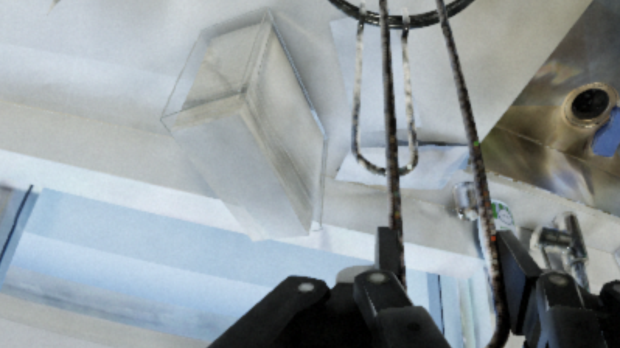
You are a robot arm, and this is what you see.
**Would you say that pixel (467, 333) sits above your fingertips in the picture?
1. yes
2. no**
2. no

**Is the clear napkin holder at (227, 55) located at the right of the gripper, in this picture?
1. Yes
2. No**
2. No

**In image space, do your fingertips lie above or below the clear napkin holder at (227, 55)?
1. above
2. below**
2. below

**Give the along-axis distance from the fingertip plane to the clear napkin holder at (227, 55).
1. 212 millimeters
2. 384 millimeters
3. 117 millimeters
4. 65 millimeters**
2. 384 millimeters

